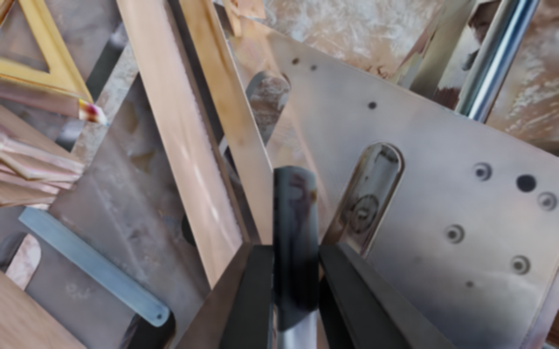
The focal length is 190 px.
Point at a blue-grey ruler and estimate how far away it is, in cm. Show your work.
Pixel: (143, 297)
Opposite edges: (24, 208), (166, 320)
Apparent size = √((166 − 24)² + (320 − 208)²) = 181 px
Actual size ≈ 17.3 cm
Depth = focal length × actual size ÷ apparent size = 190 × 17.3 ÷ 181 = 18.2 cm
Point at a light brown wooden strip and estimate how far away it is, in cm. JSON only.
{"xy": [198, 147], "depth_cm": 15.1}
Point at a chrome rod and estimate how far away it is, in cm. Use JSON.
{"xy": [502, 44], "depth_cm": 26.0}
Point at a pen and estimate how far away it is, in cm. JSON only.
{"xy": [288, 266], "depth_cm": 6.0}
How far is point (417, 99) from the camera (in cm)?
18.1
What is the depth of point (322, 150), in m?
0.180
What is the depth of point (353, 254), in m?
0.060
